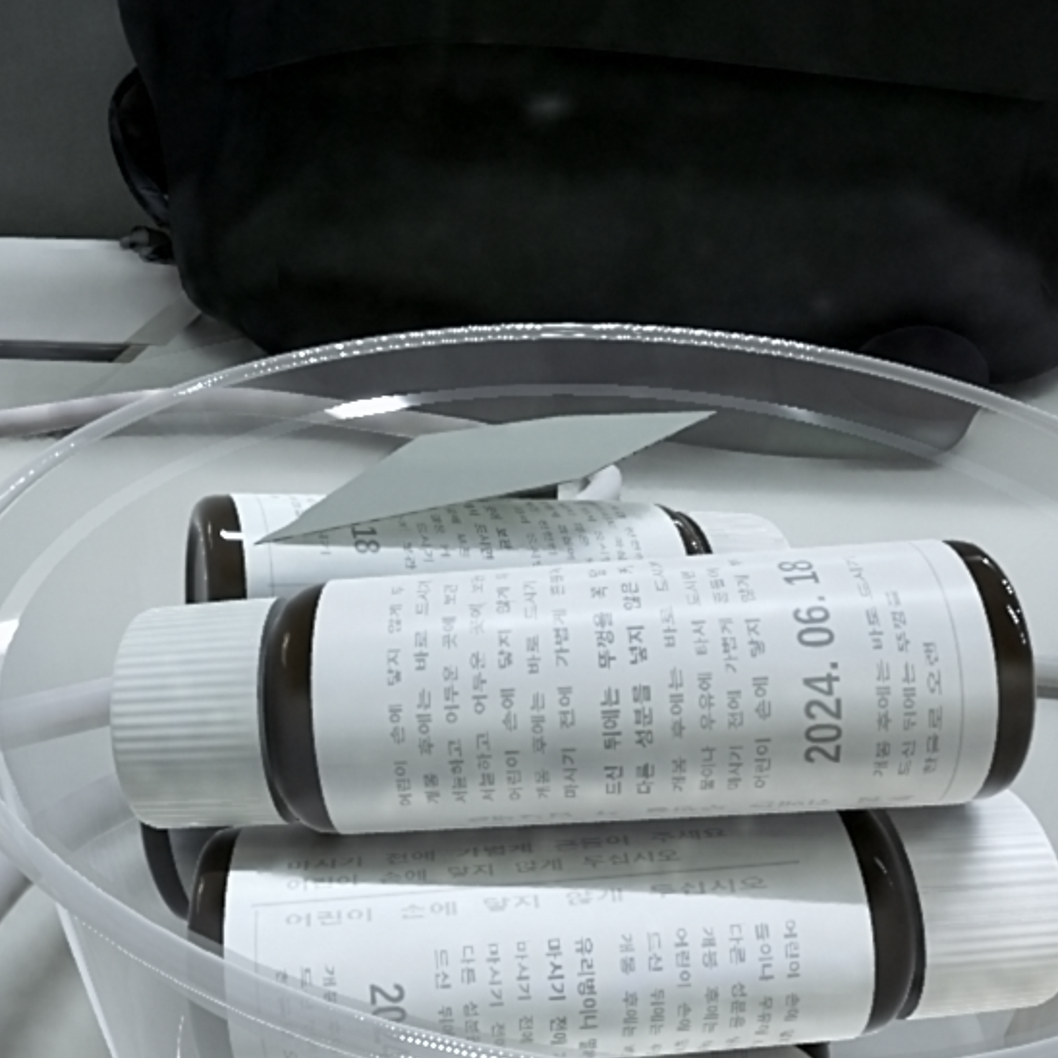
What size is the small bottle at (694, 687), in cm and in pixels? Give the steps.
Actual size ~ 6.3 cm
Edge pixels: (262, 717), (1034, 665)
Size in pixels = sqrt((1034 - 262)**2 + (717 - 665)**2) = 774 px
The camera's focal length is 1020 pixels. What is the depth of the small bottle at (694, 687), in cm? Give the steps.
Depth = focal length * actual size / size in pixels = 1020 * 6.3 / 774 = 8.3 cm
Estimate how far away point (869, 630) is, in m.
0.083
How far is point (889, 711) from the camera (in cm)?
8.2
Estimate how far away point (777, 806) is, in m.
0.088
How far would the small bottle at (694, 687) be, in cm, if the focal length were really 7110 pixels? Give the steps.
Depth = focal length * actual size / size in pixels = 7110 * 6.3 / 774 = 57.9 cm
